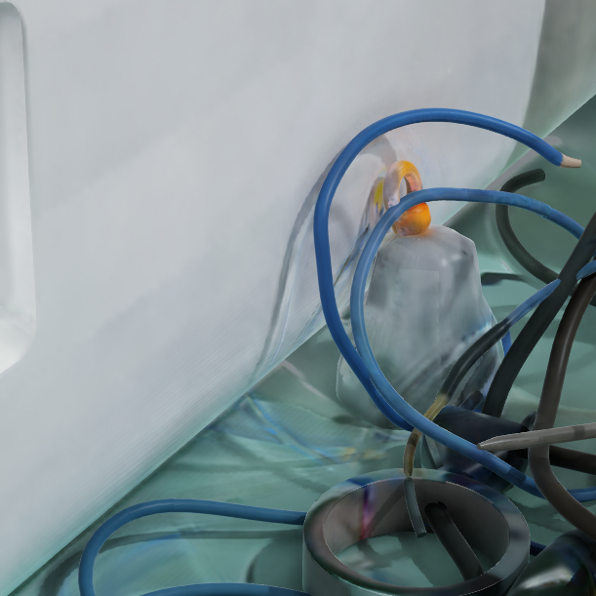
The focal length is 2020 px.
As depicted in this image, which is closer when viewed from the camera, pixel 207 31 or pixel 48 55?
pixel 48 55

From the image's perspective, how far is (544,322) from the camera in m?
0.599

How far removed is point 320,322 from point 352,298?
0.029 meters

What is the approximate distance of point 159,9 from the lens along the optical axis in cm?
47.0

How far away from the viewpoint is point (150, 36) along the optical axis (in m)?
0.470

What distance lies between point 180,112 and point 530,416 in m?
0.166

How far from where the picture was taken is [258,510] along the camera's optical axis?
0.558 m

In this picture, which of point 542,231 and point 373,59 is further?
point 542,231

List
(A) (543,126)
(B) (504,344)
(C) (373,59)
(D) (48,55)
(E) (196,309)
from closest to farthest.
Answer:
(D) (48,55), (E) (196,309), (C) (373,59), (B) (504,344), (A) (543,126)

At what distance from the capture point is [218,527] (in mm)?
567

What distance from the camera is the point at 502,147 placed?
0.690 metres

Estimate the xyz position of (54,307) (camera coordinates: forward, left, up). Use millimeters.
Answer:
(464, 56, -2)

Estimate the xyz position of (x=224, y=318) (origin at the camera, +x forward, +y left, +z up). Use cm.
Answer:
(54.0, 2.0, -0.5)

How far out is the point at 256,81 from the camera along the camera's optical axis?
20.49 inches

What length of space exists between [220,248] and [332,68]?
2.57 inches

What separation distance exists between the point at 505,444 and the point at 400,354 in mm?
83

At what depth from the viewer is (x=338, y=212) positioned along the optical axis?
58.4 cm
